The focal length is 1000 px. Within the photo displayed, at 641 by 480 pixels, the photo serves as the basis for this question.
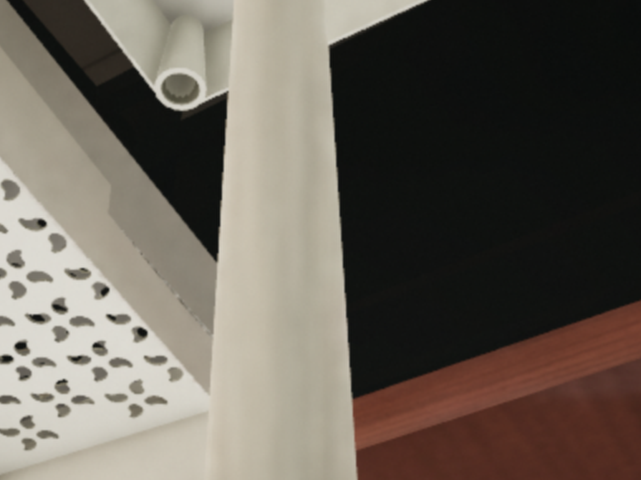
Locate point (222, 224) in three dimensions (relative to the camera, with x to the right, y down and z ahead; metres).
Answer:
(-0.013, -0.002, 0.134)

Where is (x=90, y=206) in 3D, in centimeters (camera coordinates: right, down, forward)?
(-9.1, -1.3, 39.3)

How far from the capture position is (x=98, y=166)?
1.369 ft

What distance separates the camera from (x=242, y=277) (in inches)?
4.79

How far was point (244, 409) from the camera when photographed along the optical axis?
0.351 ft

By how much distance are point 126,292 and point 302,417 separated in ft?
0.98

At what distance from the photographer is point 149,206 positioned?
45.3 cm

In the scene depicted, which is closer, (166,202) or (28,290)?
(28,290)

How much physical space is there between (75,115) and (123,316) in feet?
0.43

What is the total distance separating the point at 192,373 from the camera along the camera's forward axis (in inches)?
16.81

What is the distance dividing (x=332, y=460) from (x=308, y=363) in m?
0.01

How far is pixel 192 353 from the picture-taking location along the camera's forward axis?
436 millimetres

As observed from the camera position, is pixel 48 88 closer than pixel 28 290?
Yes

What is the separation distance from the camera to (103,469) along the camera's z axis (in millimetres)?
514

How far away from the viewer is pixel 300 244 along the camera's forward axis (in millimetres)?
125

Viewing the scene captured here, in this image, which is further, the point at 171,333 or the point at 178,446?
the point at 178,446

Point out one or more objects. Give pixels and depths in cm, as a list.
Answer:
- white pole (300, 373): 11.0 cm

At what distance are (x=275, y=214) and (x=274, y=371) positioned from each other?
0.084ft
